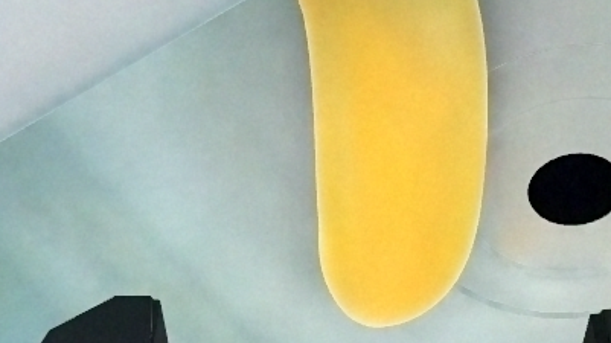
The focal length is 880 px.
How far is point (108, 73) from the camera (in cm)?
8.5
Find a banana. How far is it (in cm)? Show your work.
Pixel: (404, 67)
Edge pixels: (313, 120), (487, 106)
Span in pixels = √((487 - 313)² + (120 - 106)²) = 175 px
Physical span ≈ 2.5 cm
Depth = focal length · physical span / span in pixels = 880 · 2.5 / 175 = 12.6 cm
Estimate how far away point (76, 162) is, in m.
0.17
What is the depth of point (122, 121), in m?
0.16
